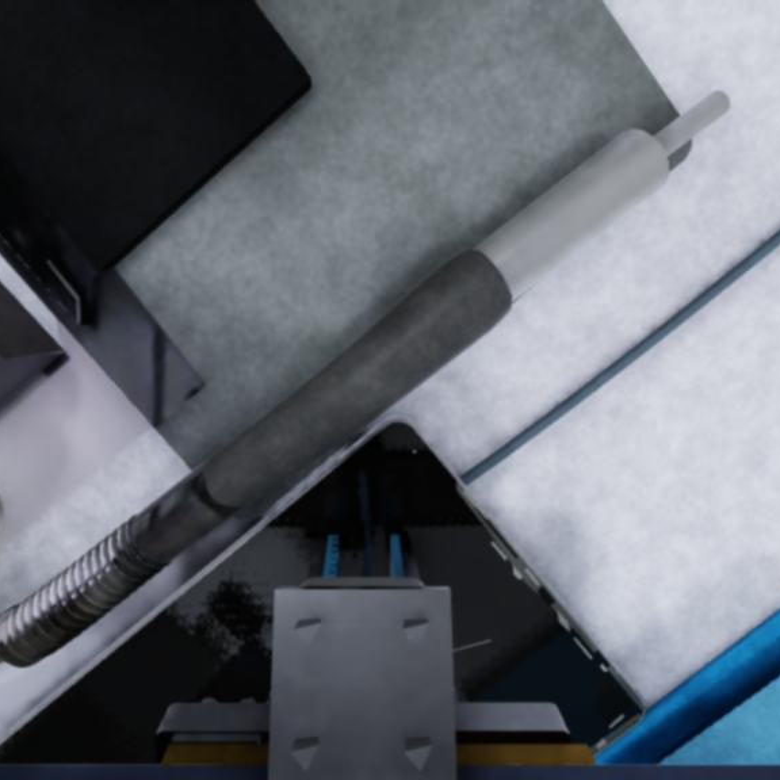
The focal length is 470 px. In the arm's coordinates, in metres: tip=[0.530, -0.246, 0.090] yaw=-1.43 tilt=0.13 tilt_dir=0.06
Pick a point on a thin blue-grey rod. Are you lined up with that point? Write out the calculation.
Thin blue-grey rod: pixel (524, 439)
Spot straight below the gripper: (363, 542)
Offset right in the image ≈ 0.065 m
Offset up in the image ≈ 0.041 m
Image right, in the arm's axes = (cos(yaw), sin(yaw)) = (cos(-1.43), sin(-1.43)) = (0.140, -0.990)
Image up, in the arm's axes = (-sin(yaw), cos(yaw)) = (0.990, 0.140)
Move = offset right · image right + offset up · image up = 0.065 · (0.140, -0.990) + 0.041 · (0.990, 0.140) = (0.050, -0.059) m
Target = tip + move = (0.530, -0.246) + (0.050, -0.059) = (0.580, -0.305) m
Length of the move = √(0.050² + (-0.059)²) = 0.077 m
Lined up (within 0.02 m)? 0.077 ≥ 0.02, so no
